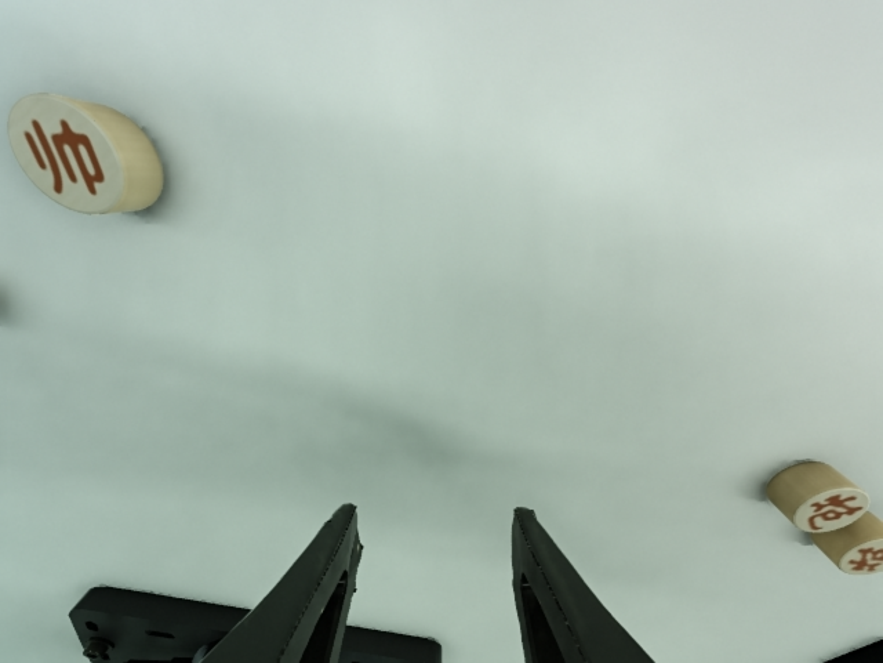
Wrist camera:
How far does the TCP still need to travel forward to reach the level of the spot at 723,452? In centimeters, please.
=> That'd be 3.4 cm.
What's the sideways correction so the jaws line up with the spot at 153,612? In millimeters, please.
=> Just about 149 mm left.
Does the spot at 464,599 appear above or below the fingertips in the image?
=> The spot at 464,599 appears below the fingertips in the image.
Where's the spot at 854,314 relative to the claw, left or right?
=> From what I can see, right.
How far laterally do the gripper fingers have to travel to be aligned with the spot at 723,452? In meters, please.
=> 0.110 m right, more or less.
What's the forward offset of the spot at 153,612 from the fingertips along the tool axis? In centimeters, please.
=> I'd say 3.8 cm.
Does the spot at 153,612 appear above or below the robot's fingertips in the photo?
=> In the photo, the spot at 153,612 is below the robot's fingertips.
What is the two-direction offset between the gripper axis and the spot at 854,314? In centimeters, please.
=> Move the gripper 12.8 cm right and 5.0 cm up.
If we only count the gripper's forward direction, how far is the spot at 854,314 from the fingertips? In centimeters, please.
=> Around 3.1 cm to go.
